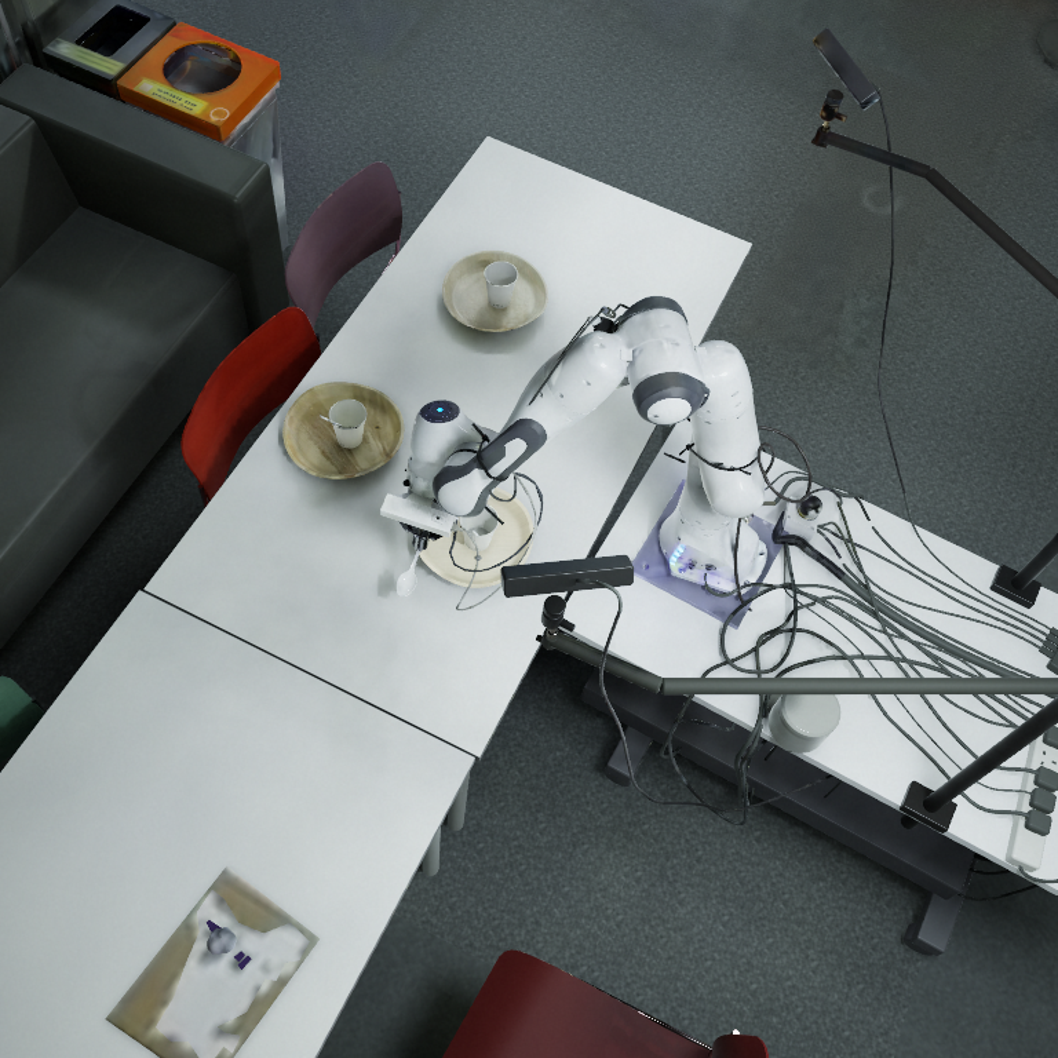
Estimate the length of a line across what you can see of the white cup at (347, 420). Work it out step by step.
Actual size ≈ 10.3 cm
Edges: (347, 399), (347, 447)
Size in pixels = 447 − 399 = 48 px
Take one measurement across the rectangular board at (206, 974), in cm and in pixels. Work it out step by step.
Actual size ≈ 20.9 cm
Edges: (166, 942), (262, 1017)
Size in pixels = √((262 − 166)² + (1017 − 942)²) = 122 px
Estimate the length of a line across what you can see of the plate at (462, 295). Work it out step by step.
Actual size ≈ 24.8 cm
Edges: (442, 291), (547, 291)
Size in pixels = 547 − 442 = 105 px
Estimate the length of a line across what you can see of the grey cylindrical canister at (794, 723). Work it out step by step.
Actual size ≈ 13.5 cm
Edges: (768, 723), (838, 723)
Size in pixels = 838 − 768 = 70 px
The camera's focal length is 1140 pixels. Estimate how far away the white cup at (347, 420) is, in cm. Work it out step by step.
Depth = focal length × actual size / size in pixels = 1140 × 10.3 / 48 = 244.6 cm
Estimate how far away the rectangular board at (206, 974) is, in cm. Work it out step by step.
Depth = focal length × actual size / size in pixels = 1140 × 20.9 / 122 = 195.3 cm
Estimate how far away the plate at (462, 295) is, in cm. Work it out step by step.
Depth = focal length × actual size / size in pixels = 1140 × 24.8 / 105 = 269.3 cm
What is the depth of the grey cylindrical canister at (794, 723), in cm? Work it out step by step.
Depth = focal length × actual size / size in pixels = 1140 × 13.5 / 70 = 219.9 cm
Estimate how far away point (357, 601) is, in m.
2.282
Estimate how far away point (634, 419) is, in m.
2.562
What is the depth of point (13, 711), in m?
2.200
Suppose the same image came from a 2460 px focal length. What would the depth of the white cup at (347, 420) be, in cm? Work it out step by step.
Depth = focal length × actual size / size in pixels = 2460 × 10.3 / 48 = 527.9 cm
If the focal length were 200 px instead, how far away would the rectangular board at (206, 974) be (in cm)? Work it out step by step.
Depth = focal length × actual size / size in pixels = 200 × 20.9 / 122 = 34.3 cm
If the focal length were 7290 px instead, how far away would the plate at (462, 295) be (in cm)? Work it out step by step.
Depth = focal length × actual size / size in pixels = 7290 × 24.8 / 105 = 1721.8 cm
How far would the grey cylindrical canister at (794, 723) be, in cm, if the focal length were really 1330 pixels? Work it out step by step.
Depth = focal length × actual size / size in pixels = 1330 × 13.5 / 70 = 256.5 cm
